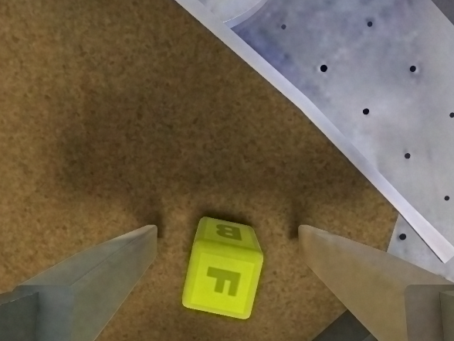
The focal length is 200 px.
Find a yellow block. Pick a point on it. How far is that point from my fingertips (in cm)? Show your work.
Where the fingertips would meet: at (227, 241), depth ~ 11.0 cm
Yellow block: at (222, 261), depth ~ 9.0 cm
Forward = object depth - fingertip depth = 9.0 - 11.0 = -2.0 cm
Right of the fingertips ~ -0.3 cm
Down from the fingertips ~ 0.1 cm
Distance = sqrt(forward**2 + right**2 + down**2) = sqrt((-2.0)**2 + (-0.3)**2 + 0.1**2) = 2.0 cm
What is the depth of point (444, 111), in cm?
31.7
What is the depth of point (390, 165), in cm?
32.4
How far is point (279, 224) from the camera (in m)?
0.124
